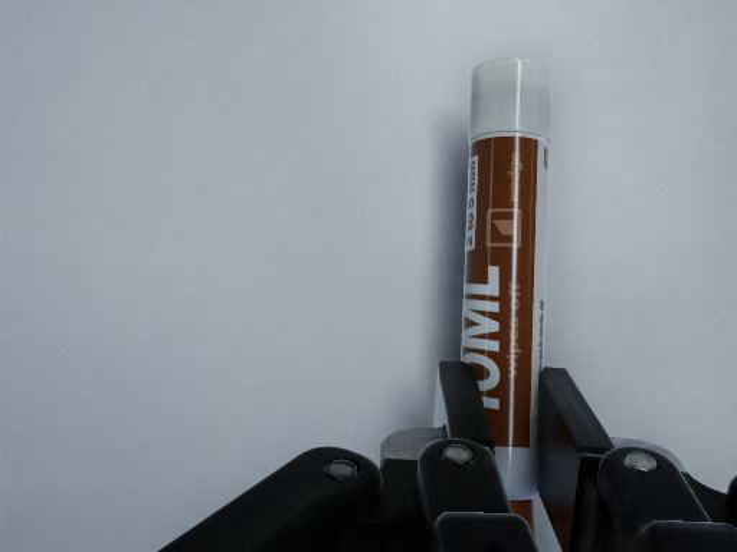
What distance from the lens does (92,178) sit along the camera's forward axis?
195 millimetres

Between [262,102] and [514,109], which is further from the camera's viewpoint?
[262,102]

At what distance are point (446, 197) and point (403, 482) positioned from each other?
0.089 meters

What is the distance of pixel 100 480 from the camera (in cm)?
18.7

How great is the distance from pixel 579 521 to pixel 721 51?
13.1 cm

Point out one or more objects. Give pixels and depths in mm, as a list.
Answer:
- marker (510, 309): 160 mm

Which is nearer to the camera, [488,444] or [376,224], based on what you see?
[488,444]

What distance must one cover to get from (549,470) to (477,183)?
0.061 m

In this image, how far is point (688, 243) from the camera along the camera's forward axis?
0.638ft

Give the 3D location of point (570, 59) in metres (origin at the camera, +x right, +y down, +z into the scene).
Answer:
(0.051, -0.055, 0.200)

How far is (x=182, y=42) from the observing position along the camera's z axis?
0.655ft

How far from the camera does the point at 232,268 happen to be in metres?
0.193

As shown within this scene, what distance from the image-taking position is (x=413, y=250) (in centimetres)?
19.4

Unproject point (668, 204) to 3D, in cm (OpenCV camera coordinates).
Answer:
(7.5, -1.8, 19.6)

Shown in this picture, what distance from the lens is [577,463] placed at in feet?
0.435

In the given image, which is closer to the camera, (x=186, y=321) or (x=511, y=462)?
(x=511, y=462)

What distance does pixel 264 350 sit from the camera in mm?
191
